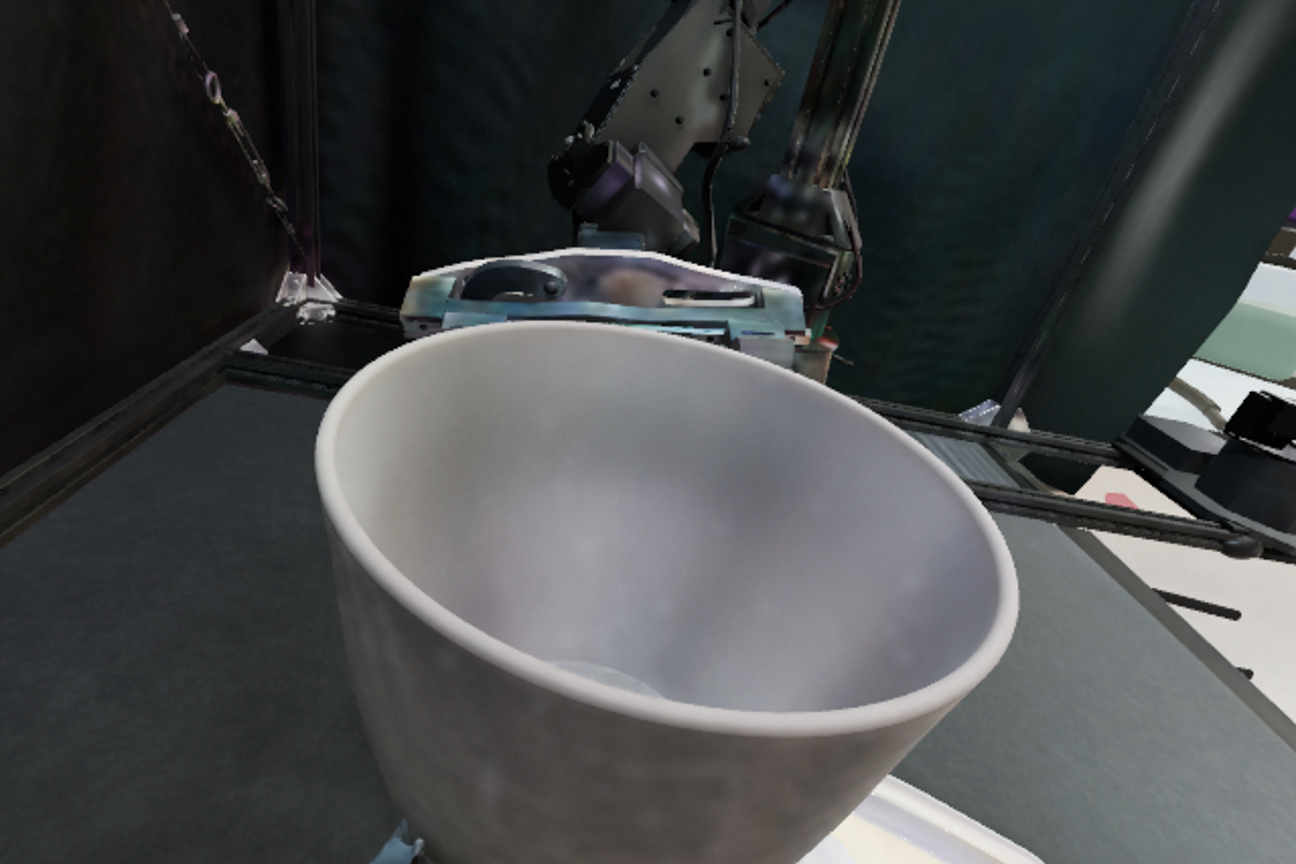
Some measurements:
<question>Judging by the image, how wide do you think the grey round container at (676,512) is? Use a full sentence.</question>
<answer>A gripper closing on the grey round container at (676,512) needs an opening of about 0.12 m.</answer>
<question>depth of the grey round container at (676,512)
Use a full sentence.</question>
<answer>The estimated depth of the grey round container at (676,512) from the camera is 0.20 m.</answer>
